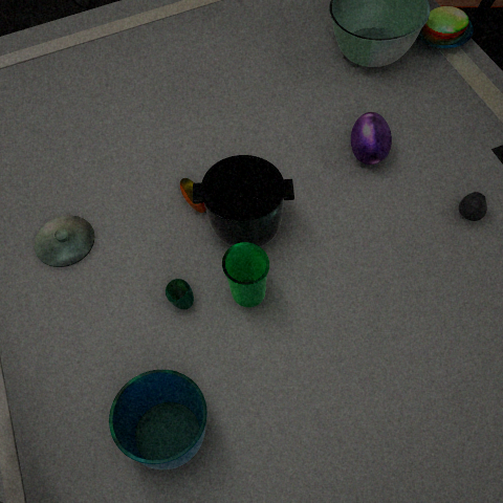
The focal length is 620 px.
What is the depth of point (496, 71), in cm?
102.5
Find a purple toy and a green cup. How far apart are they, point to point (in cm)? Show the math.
Purple toy: pixel (366, 148), depth: about 90.7 cm
Green cup: pixel (246, 279), depth: about 85.6 cm
Gap across the image: about 26.1 cm
Depth gap = 90.7 - 85.6 = 5.1 cm
Total distance = sqrt(gap across the image^2 + depth gap^2) = sqrt(26.1^2 + 5.1^2) = 26.6 cm
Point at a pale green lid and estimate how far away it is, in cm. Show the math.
Position in the image: (57, 248)
Opposite edges: (34, 241), (94, 241)
Apparent size = 94 - 34 = 60 px
Actual size: about 9.1 cm
Distance from the camera = focal length * actual size / apparent size = 620 * 9.1 / 60 = 94.0 cm
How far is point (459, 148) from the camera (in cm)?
94.7
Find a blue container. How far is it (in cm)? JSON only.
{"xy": [165, 403], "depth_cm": 77.1}
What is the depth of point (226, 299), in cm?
84.5
